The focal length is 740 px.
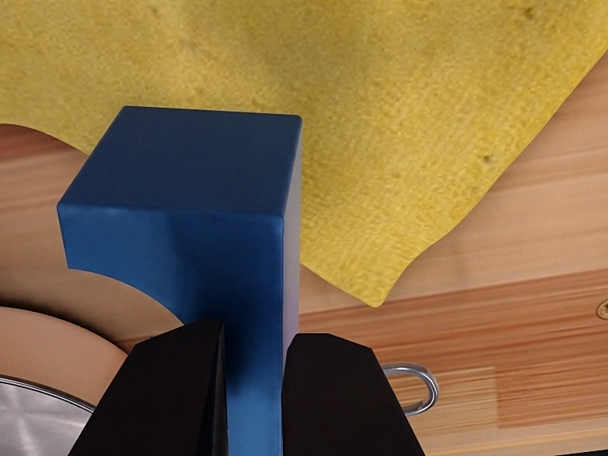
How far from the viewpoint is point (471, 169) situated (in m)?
0.16

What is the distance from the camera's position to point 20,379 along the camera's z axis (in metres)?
0.17

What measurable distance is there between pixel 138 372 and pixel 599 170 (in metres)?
0.12

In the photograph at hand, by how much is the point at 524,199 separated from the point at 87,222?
11.0 cm

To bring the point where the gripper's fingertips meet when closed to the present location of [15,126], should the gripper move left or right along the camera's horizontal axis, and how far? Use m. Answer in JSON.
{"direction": "left", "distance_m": 0.055}

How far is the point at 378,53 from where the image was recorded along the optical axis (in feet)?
0.46

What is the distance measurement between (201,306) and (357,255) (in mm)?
75

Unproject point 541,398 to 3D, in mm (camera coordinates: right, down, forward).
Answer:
(69, 50, 219)

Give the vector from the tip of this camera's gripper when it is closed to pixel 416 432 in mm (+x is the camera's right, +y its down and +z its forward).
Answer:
(41, 43, 122)

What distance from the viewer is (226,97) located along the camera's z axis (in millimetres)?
145

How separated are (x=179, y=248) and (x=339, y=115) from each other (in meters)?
0.06

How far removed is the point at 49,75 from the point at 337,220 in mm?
67

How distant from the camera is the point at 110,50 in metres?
0.14

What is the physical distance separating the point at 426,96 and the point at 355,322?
0.07 metres

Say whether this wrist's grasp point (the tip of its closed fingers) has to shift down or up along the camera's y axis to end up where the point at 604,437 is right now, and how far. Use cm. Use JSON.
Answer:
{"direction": "down", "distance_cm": 4.5}

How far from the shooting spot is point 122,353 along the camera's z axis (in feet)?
0.64

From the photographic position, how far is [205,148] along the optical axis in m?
0.11

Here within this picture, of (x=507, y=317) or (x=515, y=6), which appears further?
(x=507, y=317)

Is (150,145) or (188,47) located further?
(188,47)

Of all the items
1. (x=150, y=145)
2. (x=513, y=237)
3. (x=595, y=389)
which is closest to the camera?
(x=150, y=145)

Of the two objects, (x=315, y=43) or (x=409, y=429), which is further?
(x=315, y=43)

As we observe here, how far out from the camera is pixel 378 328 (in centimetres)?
19.9

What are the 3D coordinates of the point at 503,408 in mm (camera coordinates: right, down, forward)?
(59, 53, 222)

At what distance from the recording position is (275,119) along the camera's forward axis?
0.12 meters

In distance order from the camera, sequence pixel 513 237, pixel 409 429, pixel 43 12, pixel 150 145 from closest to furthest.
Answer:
1. pixel 409 429
2. pixel 150 145
3. pixel 43 12
4. pixel 513 237

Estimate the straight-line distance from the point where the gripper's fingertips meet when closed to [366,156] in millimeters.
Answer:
63

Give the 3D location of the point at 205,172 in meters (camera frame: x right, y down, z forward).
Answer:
(-0.014, -0.008, 0.103)
